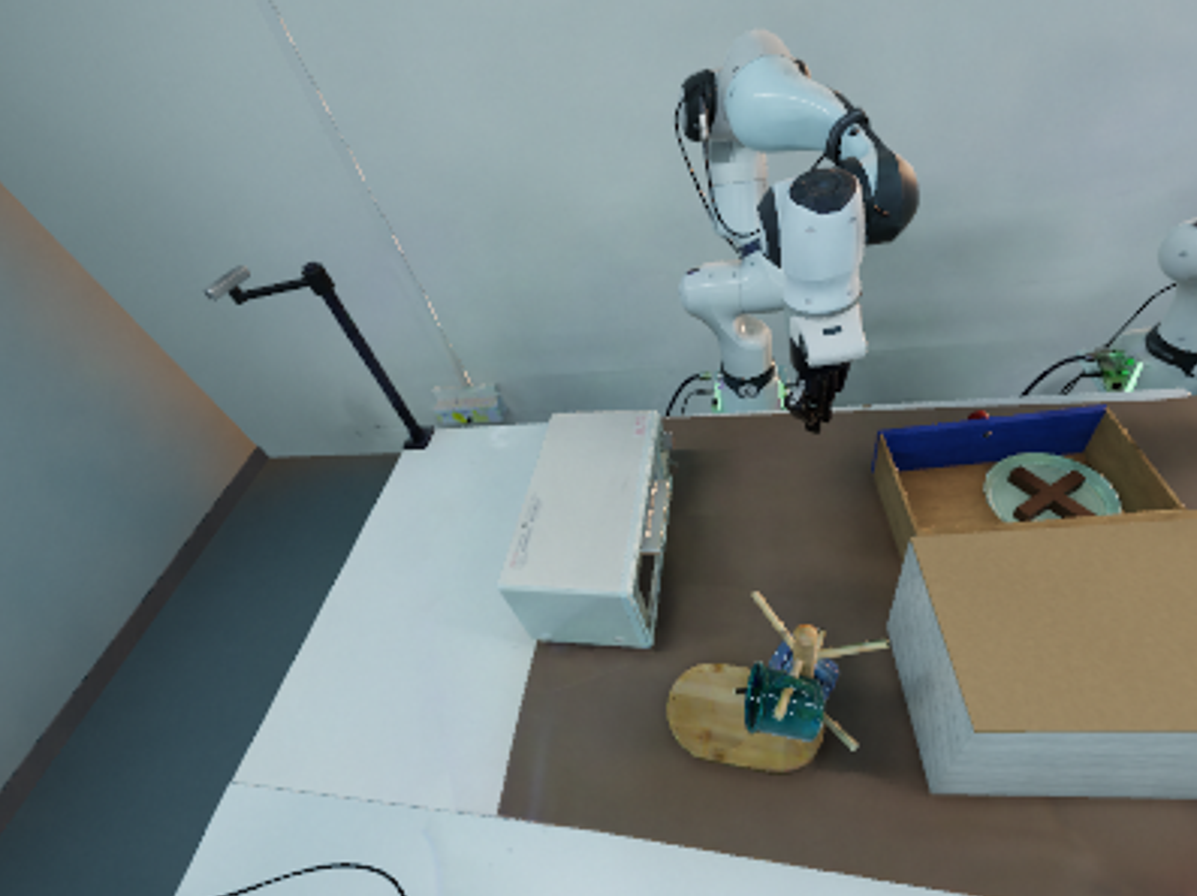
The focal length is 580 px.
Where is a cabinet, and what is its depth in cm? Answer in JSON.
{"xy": [1135, 622], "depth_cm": 59.8}
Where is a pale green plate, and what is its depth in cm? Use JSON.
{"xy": [1002, 502], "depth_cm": 97.6}
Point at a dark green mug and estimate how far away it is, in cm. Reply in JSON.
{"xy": [809, 722], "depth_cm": 61.4}
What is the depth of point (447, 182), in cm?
160.6
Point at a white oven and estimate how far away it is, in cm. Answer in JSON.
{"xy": [580, 556], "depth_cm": 85.0}
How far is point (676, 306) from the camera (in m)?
1.792
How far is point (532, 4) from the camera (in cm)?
127.1
